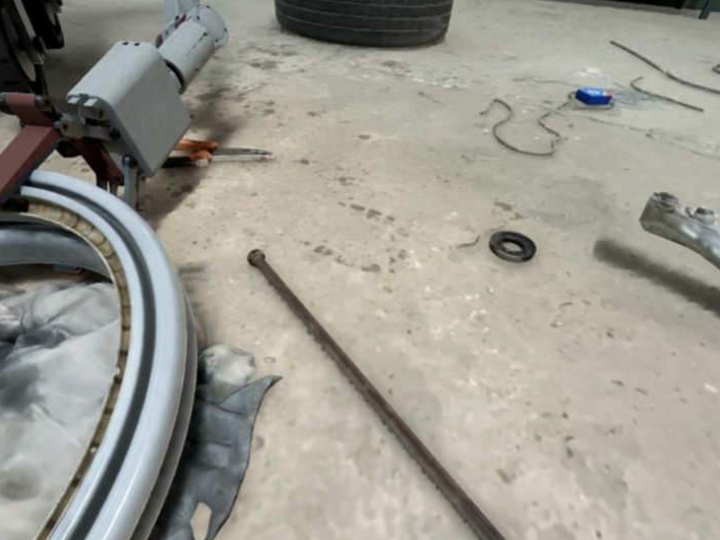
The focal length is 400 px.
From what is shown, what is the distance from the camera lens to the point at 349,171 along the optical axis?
1.739 feet

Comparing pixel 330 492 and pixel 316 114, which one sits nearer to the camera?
pixel 330 492

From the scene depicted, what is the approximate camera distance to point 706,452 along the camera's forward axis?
0.844 ft

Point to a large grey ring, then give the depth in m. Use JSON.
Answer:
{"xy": [124, 431], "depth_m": 0.169}

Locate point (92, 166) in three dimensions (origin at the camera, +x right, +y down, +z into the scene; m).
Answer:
(-0.224, -0.087, 0.338)

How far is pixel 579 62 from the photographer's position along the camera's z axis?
3.593 ft

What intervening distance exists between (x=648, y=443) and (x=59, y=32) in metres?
1.172

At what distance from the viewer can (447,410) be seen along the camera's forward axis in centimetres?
27.2

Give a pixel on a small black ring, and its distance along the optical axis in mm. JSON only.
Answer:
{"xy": [497, 239], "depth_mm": 425}

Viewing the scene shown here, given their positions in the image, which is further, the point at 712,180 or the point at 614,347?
the point at 712,180

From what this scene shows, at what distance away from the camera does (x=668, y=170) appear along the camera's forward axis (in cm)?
59.0

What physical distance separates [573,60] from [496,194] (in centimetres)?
89.2

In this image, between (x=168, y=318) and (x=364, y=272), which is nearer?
(x=168, y=318)

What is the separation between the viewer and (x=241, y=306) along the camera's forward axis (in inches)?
13.22

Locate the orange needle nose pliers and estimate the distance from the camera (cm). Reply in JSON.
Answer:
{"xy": [218, 154], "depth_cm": 52.7}

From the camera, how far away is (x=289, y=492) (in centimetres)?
22.8

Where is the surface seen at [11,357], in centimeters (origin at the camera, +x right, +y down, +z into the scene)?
(-23.0, 5.8, 26.6)

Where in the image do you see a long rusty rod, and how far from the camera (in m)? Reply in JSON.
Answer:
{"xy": [430, 468], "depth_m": 0.231}

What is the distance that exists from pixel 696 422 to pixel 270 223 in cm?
40.2

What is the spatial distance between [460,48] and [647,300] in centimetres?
102.0

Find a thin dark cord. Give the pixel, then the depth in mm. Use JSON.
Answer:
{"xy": [668, 74], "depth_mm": 1021}

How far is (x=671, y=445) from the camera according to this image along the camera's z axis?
25.9 centimetres
